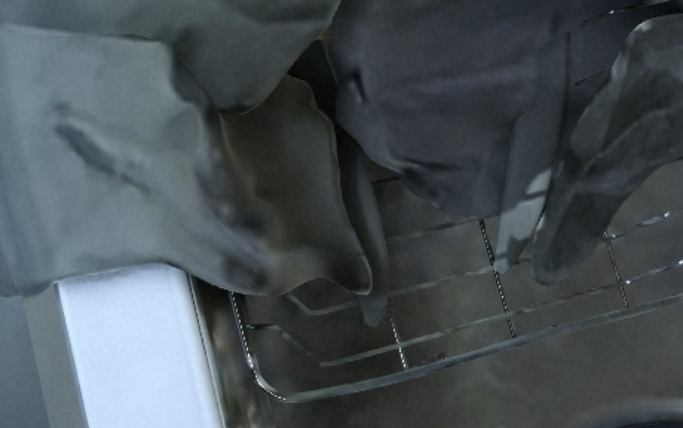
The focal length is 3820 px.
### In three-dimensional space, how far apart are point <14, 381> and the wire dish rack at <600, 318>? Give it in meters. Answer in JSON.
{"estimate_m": 0.90}

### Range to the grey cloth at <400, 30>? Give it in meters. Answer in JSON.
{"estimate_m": 1.80}

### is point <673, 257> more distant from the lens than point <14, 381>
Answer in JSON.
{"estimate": false}

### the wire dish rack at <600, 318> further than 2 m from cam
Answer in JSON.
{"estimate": false}

